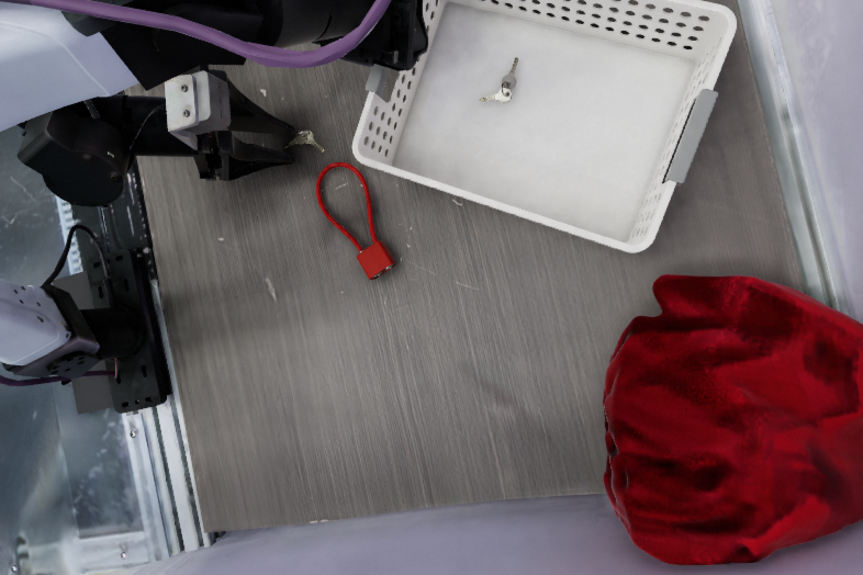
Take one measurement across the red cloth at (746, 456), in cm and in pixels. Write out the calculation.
Physical size ≈ 22.0 cm
Opposite edges: (746, 276), (746, 562)
Size in the image = 562 - 276 = 286 px
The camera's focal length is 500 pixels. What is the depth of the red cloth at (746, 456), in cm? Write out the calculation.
Distance = focal length × physical size / size in the image = 500 × 22.0 / 286 = 38.5 cm
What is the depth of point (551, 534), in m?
0.459
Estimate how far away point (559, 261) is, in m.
0.523
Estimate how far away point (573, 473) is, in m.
0.522
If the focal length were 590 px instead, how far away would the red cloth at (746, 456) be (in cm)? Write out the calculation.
Distance = focal length × physical size / size in the image = 590 × 22.0 / 286 = 45.4 cm
